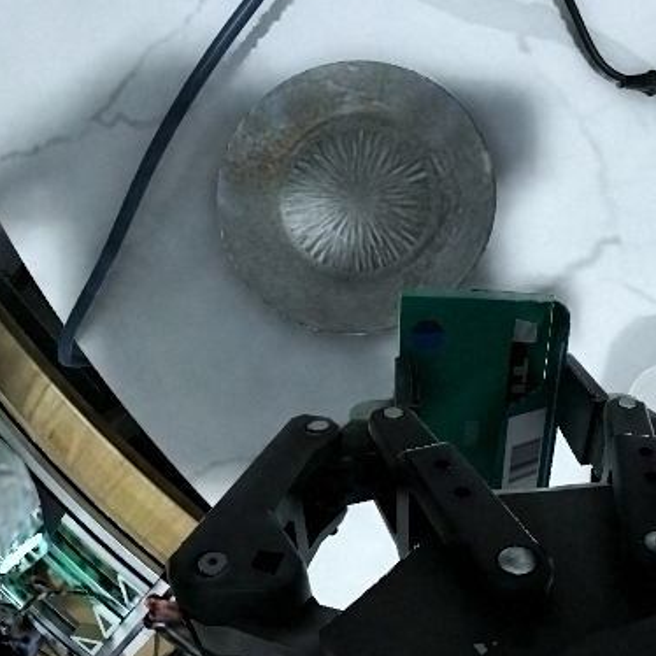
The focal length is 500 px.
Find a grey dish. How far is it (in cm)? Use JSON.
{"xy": [395, 160], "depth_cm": 24.4}
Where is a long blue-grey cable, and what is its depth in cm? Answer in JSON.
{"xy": [225, 42], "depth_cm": 18.8}
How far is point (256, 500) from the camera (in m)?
0.087
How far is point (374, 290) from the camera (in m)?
0.248
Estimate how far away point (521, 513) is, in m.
0.088
